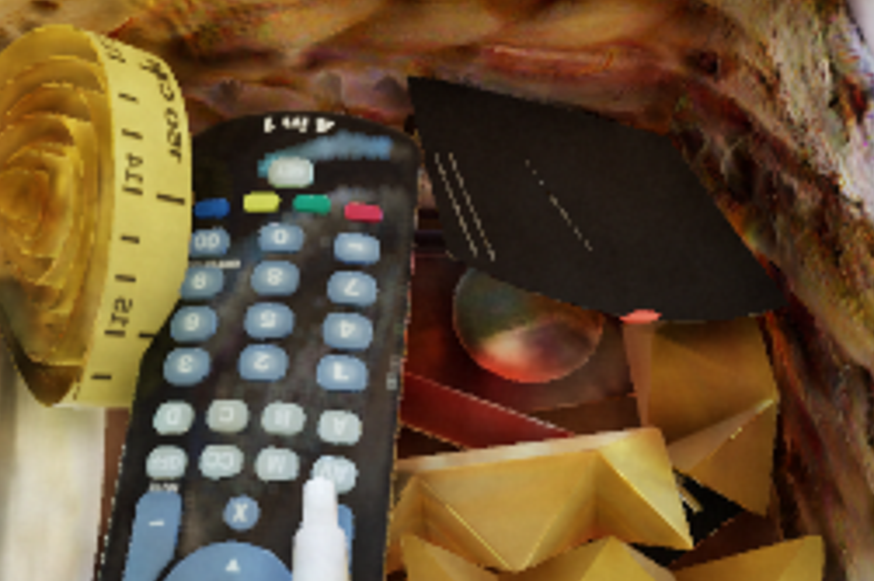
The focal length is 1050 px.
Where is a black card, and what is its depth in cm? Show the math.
Pixel: (503, 182)
Edge pixels: (425, 168), (755, 258)
Apparent size = sqrt((755 - 425)**2 + (258 - 168)**2) = 342 px
True size ~ 7.0 cm
Depth = focal length * true size / apparent size = 1050 * 7.0 / 342 = 21.5 cm
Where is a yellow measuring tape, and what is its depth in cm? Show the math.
Pixel: (102, 126)
Edge pixels: (71, 24), (71, 406)
Apparent size = 406 - 24 = 382 px
True size ~ 7.1 cm
Depth = focal length * true size / apparent size = 1050 * 7.1 / 382 = 19.5 cm
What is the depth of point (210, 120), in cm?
23.3
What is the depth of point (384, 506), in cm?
17.8
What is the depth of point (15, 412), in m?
0.203
